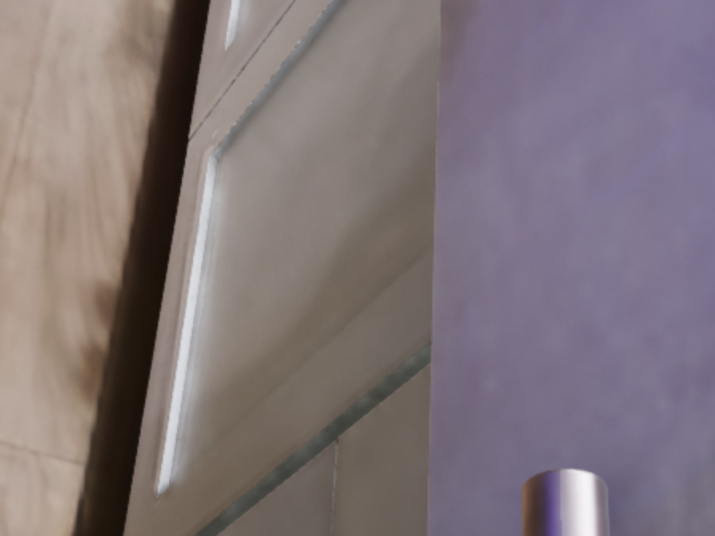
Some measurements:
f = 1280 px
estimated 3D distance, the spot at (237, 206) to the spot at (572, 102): 69 centimeters.
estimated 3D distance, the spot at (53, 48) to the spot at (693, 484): 114 centimeters.
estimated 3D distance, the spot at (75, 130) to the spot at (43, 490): 36 centimeters.
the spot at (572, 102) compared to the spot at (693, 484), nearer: The spot at (693, 484).
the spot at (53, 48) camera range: 126 centimeters.
